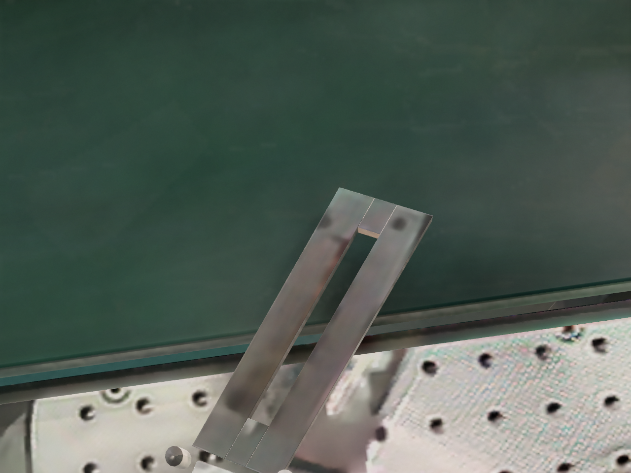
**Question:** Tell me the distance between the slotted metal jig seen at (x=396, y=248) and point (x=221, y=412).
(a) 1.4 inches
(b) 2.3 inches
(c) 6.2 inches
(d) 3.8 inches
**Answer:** d

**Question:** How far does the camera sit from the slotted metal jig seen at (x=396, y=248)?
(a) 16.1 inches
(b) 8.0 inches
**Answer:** a

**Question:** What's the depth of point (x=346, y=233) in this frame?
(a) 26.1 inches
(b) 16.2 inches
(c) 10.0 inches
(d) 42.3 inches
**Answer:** b

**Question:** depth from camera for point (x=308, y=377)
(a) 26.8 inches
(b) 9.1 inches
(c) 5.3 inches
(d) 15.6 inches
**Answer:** d

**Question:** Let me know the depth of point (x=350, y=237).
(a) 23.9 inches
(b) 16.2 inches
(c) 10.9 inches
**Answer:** b

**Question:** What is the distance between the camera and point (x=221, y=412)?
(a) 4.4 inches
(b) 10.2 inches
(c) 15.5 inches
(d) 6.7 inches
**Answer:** c

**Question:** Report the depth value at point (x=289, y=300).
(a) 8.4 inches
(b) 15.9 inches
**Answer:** b

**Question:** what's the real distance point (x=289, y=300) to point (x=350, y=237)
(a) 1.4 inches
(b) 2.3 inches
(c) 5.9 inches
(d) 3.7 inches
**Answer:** a

